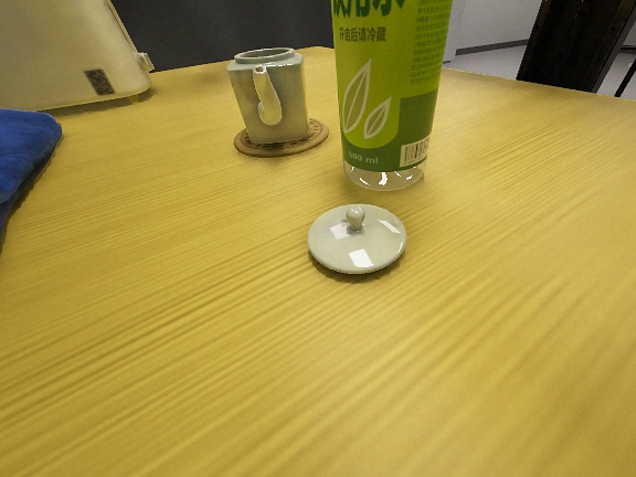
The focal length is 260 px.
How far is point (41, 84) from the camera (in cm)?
35.8
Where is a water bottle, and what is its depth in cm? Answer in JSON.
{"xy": [370, 51], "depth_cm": 12.9}
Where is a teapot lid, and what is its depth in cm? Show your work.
Location: (367, 245)
Opposite edges: (307, 239), (407, 239)
Apparent span = 407 - 307 = 100 px
Real span ≈ 5.4 cm
Distance = focal length * real span / apparent span = 260 * 5.4 / 100 = 14.0 cm
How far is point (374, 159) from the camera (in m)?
0.167
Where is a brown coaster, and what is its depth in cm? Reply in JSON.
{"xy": [298, 145], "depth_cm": 24.4}
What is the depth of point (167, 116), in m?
0.353
